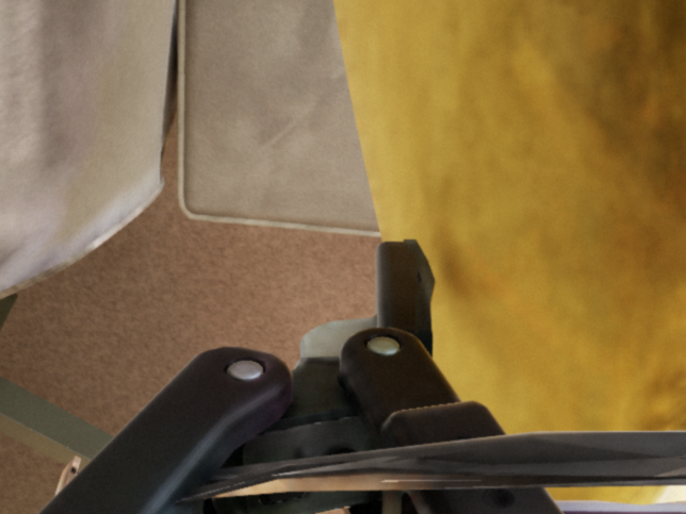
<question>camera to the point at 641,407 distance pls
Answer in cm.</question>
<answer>13.1</answer>
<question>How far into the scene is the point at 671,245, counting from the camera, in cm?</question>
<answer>10.1</answer>
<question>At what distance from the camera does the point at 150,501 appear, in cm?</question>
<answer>9.7</answer>
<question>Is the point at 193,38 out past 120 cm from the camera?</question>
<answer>no</answer>
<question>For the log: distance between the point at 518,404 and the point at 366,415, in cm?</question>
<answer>5.6</answer>
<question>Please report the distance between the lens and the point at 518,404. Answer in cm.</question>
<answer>16.3</answer>
